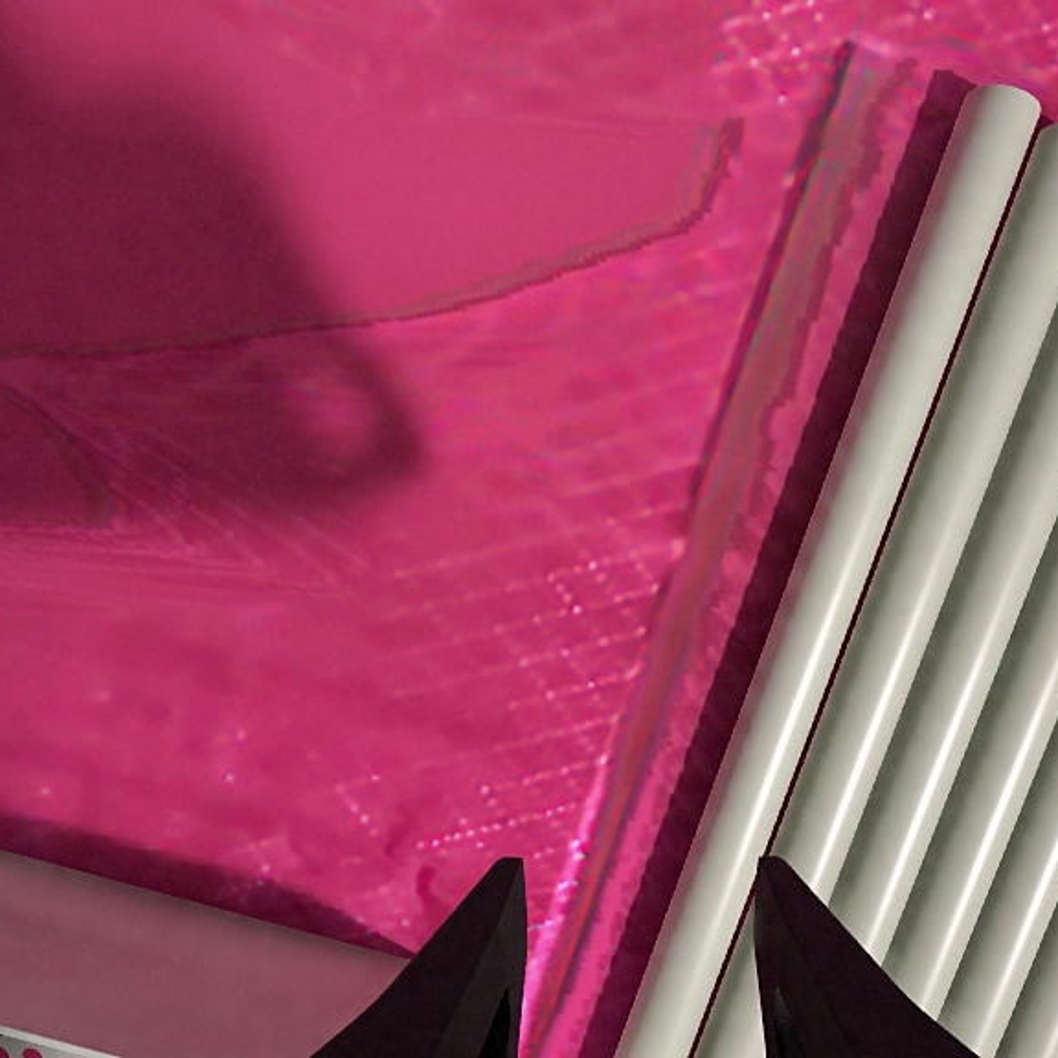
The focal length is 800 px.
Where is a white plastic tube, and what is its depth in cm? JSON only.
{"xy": [937, 267], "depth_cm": 18.5}
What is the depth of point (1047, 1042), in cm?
19.9
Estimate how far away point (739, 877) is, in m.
0.197
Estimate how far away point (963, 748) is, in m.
0.196
